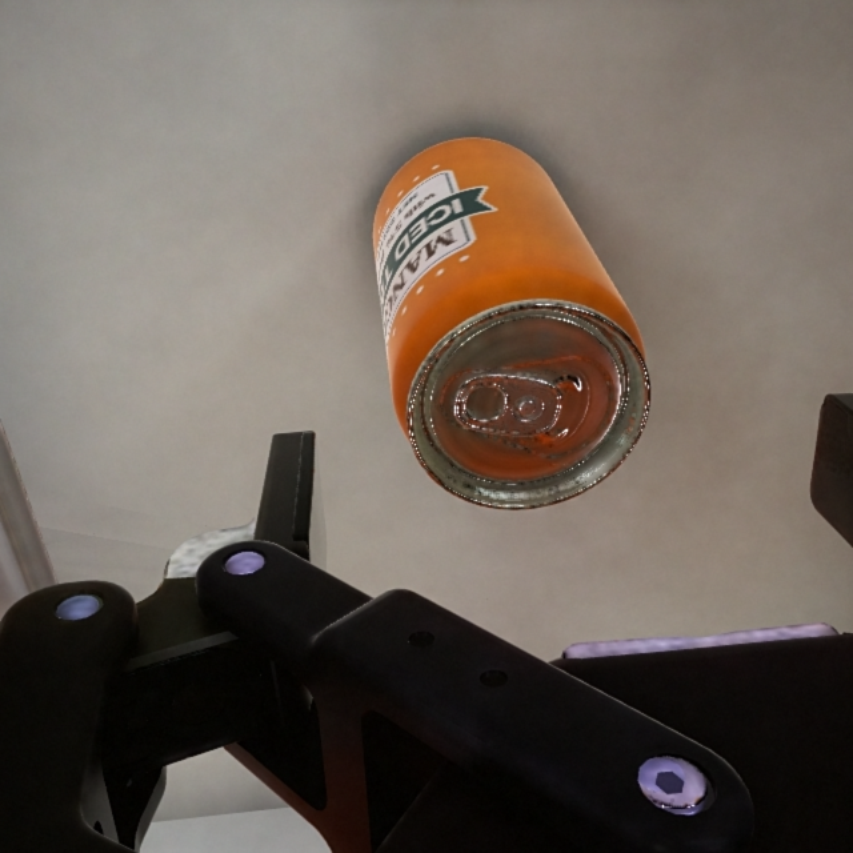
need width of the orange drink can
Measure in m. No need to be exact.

0.05 m

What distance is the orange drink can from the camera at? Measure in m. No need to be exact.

0.20 m

